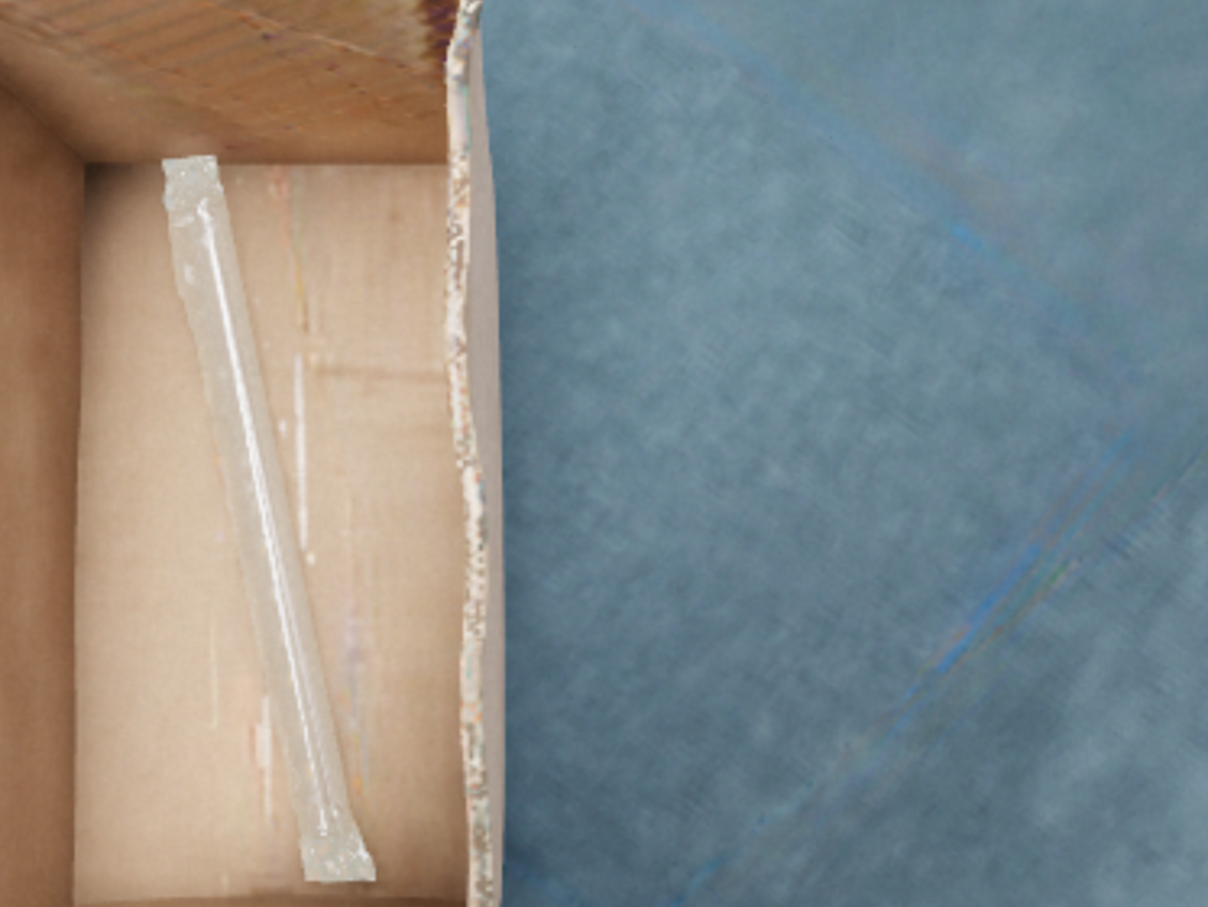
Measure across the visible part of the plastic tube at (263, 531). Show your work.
True span ≈ 21.5 cm
Edge pixels: (181, 158), (341, 880)
Span in the image = √((341 − 181)² + (880 − 158)²) = 740 px
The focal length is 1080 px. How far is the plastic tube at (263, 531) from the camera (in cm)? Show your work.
Depth = focal length × true span / span in the image = 1080 × 21.5 / 740 = 31.4 cm
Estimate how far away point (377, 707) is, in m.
0.318
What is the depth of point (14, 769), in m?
0.283
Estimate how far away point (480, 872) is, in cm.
16.4
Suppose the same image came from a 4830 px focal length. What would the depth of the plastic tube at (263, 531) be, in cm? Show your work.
Depth = focal length × true span / span in the image = 4830 × 21.5 / 740 = 140.3 cm
